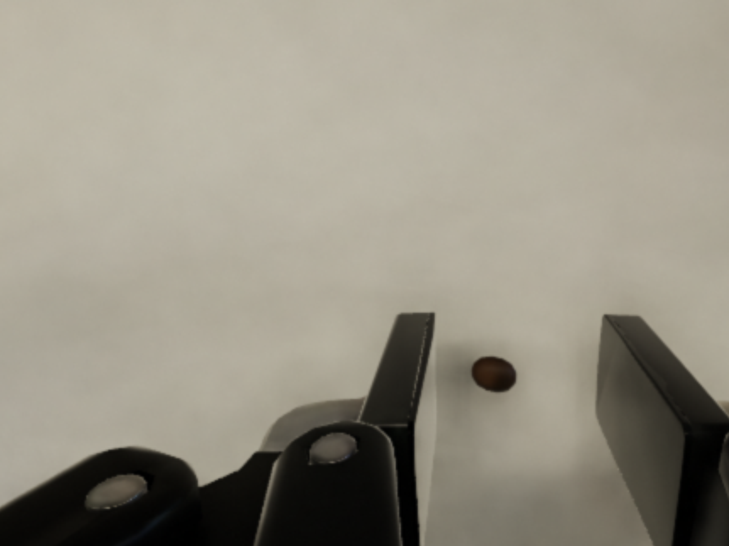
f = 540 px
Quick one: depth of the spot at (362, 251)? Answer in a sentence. The range from the camera to the spot at (362, 251) is 12.1 centimeters.
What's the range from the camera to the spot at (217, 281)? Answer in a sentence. The spot at (217, 281) lies at roughly 12.8 centimeters from the camera.
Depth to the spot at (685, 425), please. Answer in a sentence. From the lens, the spot at (685, 425) is about 5.9 centimeters away.
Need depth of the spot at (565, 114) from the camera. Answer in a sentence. The camera sees the spot at (565, 114) at a depth of 10.6 centimeters.
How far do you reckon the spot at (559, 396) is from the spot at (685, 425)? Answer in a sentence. The direct distance between the spot at (559, 396) and the spot at (685, 425) works out to 6.2 centimeters.
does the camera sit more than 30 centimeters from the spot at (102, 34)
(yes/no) no
